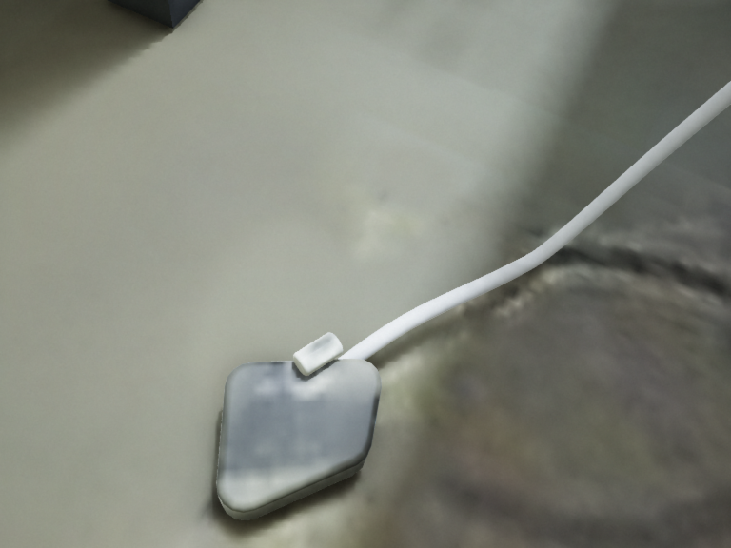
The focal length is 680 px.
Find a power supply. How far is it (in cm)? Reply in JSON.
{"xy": [269, 413], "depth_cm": 30.2}
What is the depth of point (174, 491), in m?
0.306
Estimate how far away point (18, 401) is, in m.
0.318
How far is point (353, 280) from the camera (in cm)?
37.0
